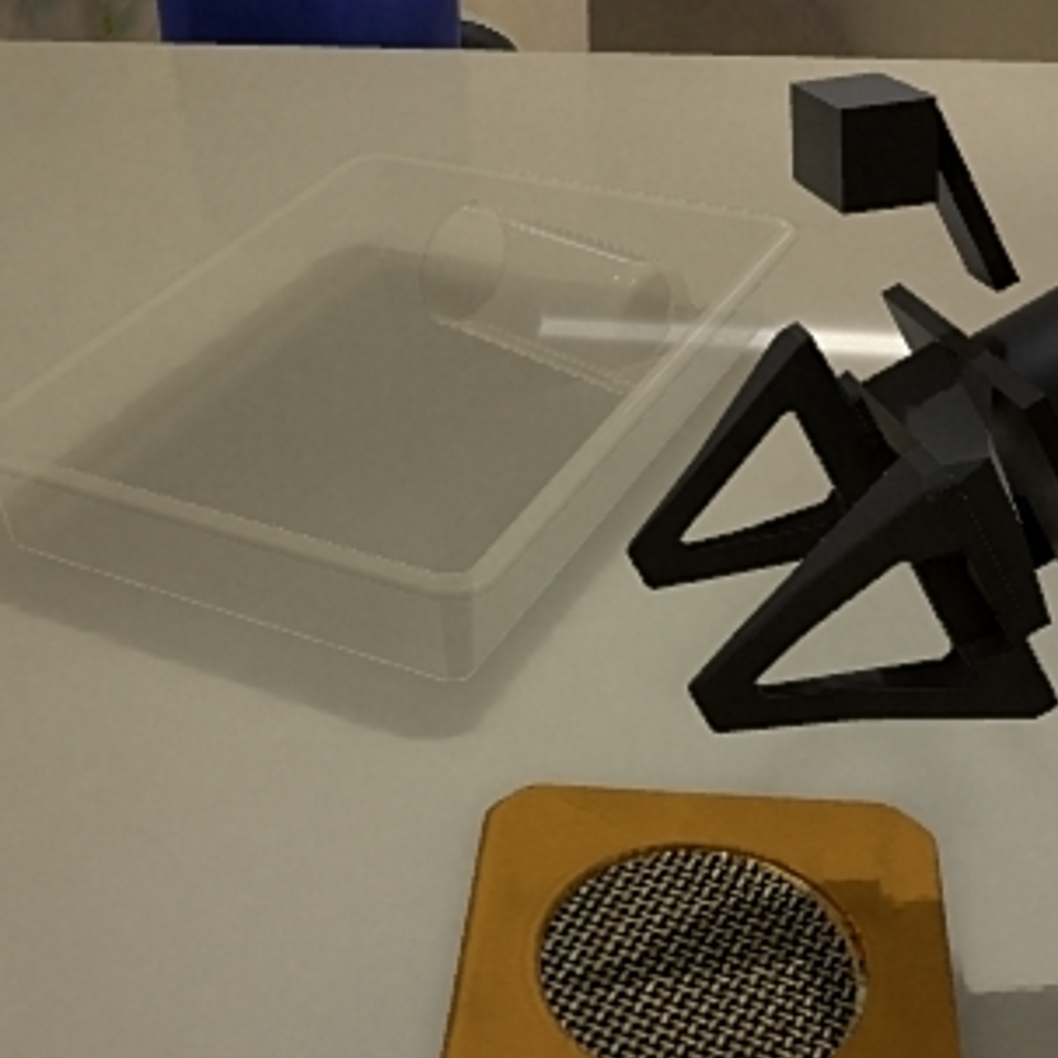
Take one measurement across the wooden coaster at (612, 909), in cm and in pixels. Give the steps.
Physical size ~ 14.5 cm
Edge pixels: (457, 962), (955, 1008)
Size in the image = sqrt((955 - 457)**2 + (1008 - 962)**2) = 500 px
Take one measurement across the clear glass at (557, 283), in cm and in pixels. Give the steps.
Physical size ~ 6.2 cm
Edge pixels: (532, 359), (575, 230)
Size in the image = sqrt((575 - 532)**2 + (359 - 230)**2) = 136 px
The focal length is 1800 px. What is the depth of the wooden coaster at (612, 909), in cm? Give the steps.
Distance = focal length * physical size / size in the image = 1800 * 14.5 / 500 = 52.2 cm
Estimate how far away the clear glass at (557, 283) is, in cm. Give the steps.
Distance = focal length * physical size / size in the image = 1800 * 6.2 / 136 = 82.1 cm
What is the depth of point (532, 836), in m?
0.584
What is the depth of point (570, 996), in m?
0.532
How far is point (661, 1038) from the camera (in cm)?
51.7
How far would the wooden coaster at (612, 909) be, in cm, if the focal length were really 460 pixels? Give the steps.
Distance = focal length * physical size / size in the image = 460 * 14.5 / 500 = 13.3 cm
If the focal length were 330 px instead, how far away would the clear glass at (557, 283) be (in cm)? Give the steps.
Distance = focal length * physical size / size in the image = 330 * 6.2 / 136 = 15.0 cm
